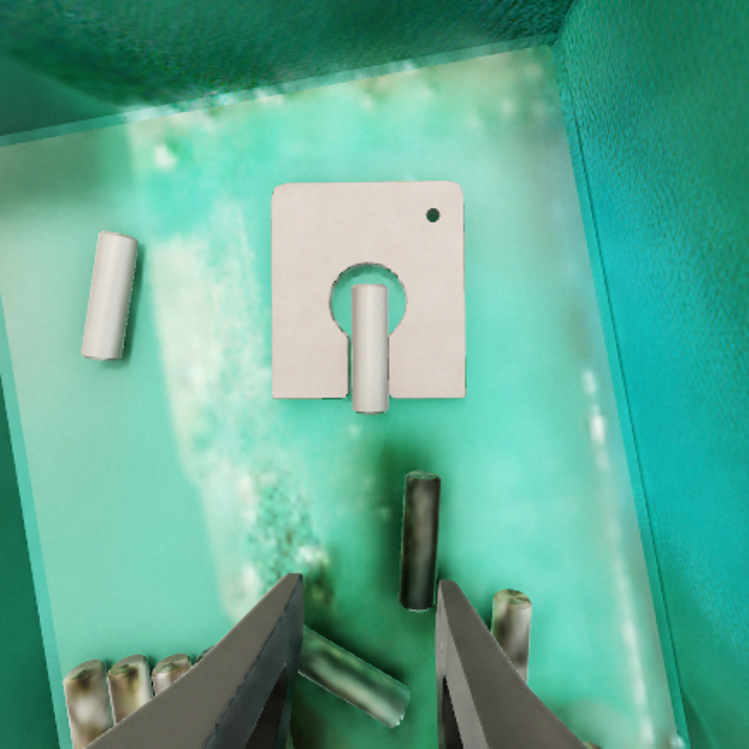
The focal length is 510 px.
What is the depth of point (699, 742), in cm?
12.8
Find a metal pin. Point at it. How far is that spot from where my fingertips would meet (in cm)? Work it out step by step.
Where the fingertips would meet: pixel (370, 603), depth ≈ 9.8 cm
Metal pin: pixel (422, 484), depth ≈ 12.8 cm
Forward = object depth − fingertip depth = 12.8 − 9.8 = 3.0 cm
Right of the fingertips ≈ 1.2 cm
Down from the fingertips ≈ -1.3 cm
Total distance = √(forward² + right² + down²) = √(3.0² + 1.2² + (-1.3)²) = 3.5 cm
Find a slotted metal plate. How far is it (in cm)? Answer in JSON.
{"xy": [346, 231], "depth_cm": 13.3}
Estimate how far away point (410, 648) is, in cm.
13.8
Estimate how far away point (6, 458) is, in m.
0.137
